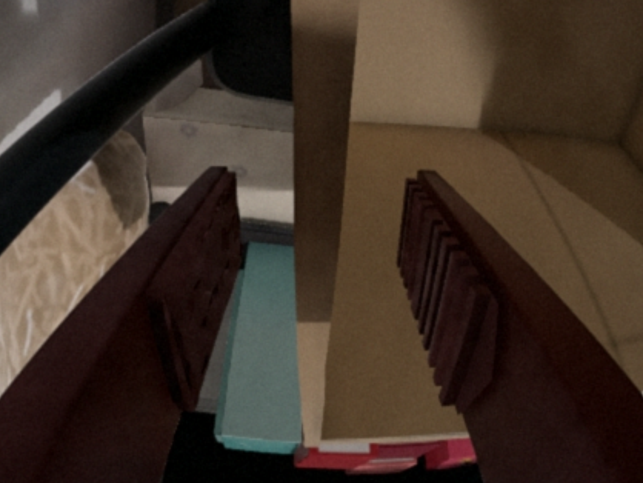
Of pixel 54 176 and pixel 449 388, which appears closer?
pixel 449 388

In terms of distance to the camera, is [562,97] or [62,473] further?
[562,97]

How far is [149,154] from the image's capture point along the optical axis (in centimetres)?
33.0

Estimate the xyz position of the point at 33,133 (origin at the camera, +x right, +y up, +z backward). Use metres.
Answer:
(-0.130, 0.045, -0.138)

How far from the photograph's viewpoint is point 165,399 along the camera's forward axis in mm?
44

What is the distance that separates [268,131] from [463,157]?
15.9 cm

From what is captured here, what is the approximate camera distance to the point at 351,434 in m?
0.142

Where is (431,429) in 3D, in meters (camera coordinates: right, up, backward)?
(0.044, -0.077, -0.143)

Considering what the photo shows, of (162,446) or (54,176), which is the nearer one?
(162,446)

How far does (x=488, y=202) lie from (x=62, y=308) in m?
0.297

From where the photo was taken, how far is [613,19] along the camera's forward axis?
0.699 ft

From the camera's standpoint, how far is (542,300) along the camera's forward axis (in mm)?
38

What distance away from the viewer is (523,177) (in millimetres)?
255

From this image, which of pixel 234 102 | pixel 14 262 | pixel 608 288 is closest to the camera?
pixel 608 288

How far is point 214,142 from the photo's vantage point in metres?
0.322

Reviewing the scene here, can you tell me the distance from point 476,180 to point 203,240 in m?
0.234

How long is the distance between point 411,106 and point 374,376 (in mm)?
209

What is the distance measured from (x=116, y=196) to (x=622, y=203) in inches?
15.47

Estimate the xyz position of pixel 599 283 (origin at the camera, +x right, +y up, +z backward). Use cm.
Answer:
(16.2, -3.0, -19.0)

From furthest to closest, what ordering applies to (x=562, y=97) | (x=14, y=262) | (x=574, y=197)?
1. (x=562, y=97)
2. (x=574, y=197)
3. (x=14, y=262)

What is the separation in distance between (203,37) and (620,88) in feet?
1.142

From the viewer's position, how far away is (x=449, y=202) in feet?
0.205

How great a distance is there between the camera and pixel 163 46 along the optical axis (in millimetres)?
193
